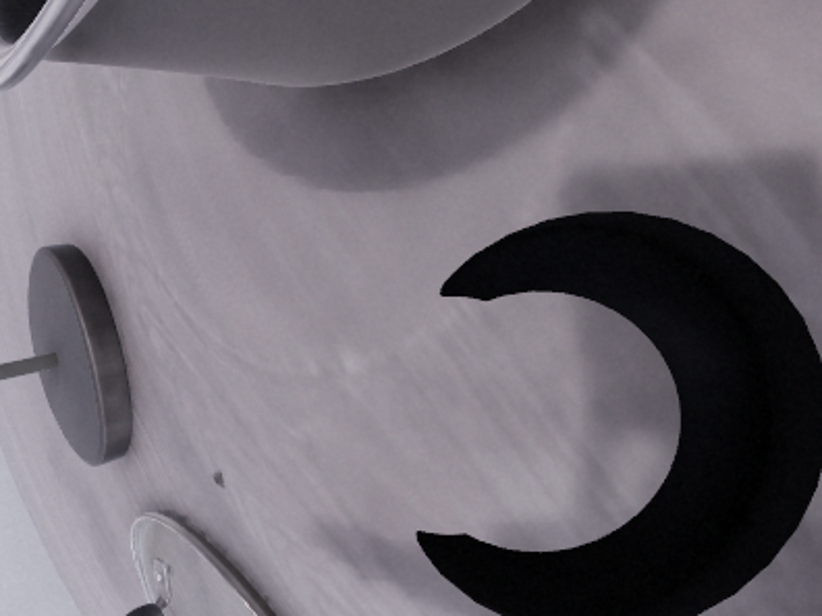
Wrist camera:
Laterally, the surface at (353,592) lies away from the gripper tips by 3 cm to the left.
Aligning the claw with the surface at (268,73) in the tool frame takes 3 cm to the left and 9 cm up.
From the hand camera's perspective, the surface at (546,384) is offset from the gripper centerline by 3 cm up.
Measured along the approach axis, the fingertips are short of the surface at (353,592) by 6 cm.
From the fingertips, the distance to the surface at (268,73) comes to 10 cm.
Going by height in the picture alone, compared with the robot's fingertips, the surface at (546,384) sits higher.
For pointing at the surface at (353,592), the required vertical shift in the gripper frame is down.
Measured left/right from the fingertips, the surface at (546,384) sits 2 cm to the right.
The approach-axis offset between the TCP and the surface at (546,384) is 3 cm.
